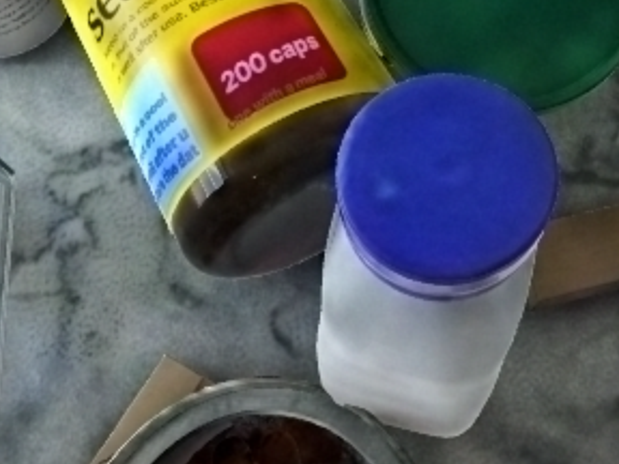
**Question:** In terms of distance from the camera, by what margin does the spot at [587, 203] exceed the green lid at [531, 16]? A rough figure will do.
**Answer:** 5 centimeters

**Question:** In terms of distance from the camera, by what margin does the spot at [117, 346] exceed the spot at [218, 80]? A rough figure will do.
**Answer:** 6 centimeters

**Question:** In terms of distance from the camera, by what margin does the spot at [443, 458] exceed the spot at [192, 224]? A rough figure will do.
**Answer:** 4 centimeters

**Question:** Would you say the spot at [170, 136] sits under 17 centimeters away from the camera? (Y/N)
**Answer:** N

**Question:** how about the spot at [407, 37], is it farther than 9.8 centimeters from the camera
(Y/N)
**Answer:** Y

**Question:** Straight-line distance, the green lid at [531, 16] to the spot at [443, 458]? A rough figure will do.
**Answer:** 14 centimeters

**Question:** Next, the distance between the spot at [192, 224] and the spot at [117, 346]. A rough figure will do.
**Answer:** 8 centimeters

